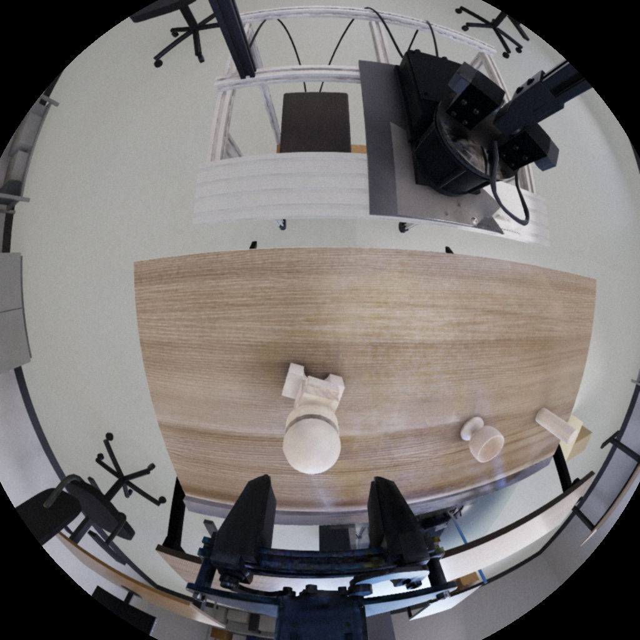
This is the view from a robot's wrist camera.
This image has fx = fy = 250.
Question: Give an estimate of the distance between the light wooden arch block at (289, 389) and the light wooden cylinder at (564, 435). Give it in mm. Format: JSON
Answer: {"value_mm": 445}

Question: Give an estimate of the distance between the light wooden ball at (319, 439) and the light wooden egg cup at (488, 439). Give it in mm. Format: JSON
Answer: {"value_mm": 249}

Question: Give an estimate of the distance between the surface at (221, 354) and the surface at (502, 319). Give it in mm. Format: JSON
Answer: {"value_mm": 368}

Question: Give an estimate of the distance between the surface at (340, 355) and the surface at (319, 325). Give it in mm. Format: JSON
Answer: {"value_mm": 42}

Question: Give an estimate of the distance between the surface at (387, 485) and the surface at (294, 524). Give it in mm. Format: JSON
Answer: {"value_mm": 360}

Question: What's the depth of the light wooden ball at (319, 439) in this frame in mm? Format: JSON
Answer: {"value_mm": 148}

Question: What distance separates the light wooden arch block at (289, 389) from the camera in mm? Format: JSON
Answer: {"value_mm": 251}

